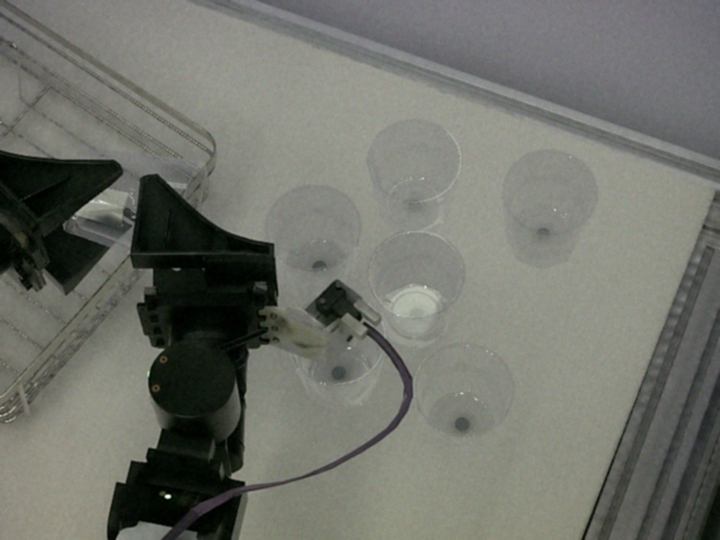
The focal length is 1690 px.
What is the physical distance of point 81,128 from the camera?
1.593m

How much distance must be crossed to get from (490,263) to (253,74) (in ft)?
0.981

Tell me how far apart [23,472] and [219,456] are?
360 mm

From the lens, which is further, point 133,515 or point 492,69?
point 492,69

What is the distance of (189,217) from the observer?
120.6 cm

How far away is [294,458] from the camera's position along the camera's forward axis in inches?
57.11

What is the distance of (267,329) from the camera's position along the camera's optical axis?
1225mm

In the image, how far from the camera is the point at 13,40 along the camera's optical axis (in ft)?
5.366

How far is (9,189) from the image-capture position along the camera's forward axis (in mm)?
1198

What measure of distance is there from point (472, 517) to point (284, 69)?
1.558 ft

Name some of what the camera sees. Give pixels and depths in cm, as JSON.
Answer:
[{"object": "clear cup", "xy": [467, 415], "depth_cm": 145.4}, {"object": "wire dish rack", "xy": [33, 368], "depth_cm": 137.5}]

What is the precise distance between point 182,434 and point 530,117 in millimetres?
616

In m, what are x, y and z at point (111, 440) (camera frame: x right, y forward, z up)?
(-0.216, 1.461, -0.147)

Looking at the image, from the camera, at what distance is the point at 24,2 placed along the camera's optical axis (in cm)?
165.4

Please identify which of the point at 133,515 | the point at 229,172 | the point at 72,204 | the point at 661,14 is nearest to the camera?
the point at 133,515

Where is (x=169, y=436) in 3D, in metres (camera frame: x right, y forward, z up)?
(-0.127, 1.118, -0.110)

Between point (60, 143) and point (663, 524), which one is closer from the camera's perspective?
point (663, 524)

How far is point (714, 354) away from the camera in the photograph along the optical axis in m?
1.495
